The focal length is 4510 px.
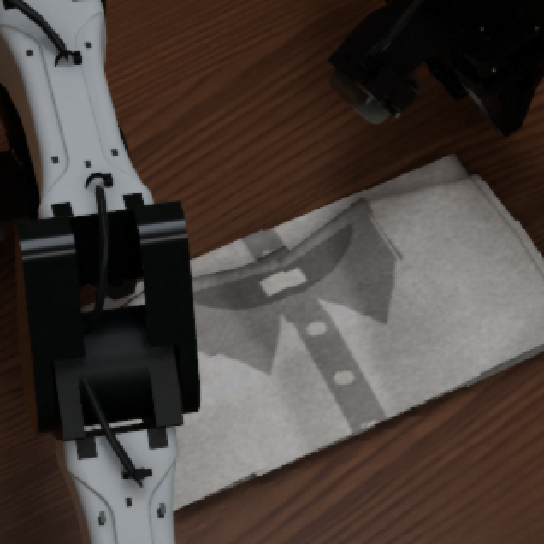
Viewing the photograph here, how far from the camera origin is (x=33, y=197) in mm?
2688

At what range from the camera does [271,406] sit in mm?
2759

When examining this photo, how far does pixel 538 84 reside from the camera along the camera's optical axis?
280.1 centimetres

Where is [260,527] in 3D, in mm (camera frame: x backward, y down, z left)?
(-2735, 155, 7)

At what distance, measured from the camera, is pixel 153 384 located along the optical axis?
244.0 cm

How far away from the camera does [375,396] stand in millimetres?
2771

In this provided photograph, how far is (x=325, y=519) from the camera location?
2740 millimetres

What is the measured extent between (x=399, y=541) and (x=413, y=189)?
0.244 meters

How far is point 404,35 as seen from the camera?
2746 millimetres

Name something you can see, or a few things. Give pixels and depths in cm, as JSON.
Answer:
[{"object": "folded cloth", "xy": [346, 363], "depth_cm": 277.7}]

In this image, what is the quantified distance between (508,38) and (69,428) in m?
0.457

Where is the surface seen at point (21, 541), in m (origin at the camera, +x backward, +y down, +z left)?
(-2.721, 0.162, 0.151)

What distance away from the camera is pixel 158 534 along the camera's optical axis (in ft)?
8.032
